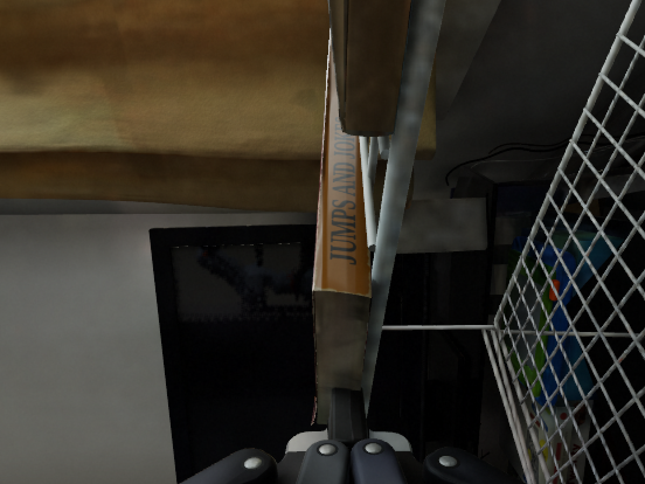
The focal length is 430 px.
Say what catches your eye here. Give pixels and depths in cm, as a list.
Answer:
- book [373,16]: 7.3 cm

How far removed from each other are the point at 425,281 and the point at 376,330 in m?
0.899

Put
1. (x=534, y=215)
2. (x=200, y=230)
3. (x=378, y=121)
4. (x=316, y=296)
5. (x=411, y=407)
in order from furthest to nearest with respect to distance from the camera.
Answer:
(x=534, y=215) > (x=411, y=407) > (x=200, y=230) > (x=316, y=296) > (x=378, y=121)

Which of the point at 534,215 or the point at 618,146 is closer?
the point at 618,146

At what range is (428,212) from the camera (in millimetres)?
812

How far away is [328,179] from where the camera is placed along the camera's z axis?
5.65 inches

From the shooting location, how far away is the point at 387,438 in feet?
0.401

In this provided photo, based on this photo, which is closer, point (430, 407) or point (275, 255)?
point (275, 255)

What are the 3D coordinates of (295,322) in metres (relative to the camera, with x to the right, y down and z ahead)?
(-0.064, 0.190, 1.013)

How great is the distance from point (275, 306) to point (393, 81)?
953mm

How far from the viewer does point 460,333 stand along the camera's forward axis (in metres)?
0.974

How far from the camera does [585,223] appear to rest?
916mm

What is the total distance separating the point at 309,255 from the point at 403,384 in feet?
1.292

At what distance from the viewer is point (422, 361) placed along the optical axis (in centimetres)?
102.5

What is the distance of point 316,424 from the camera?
1.048 m

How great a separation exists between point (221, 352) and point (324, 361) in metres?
0.938

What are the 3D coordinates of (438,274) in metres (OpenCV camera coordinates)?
(0.323, 0.091, 1.186)

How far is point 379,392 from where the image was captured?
41.02 inches
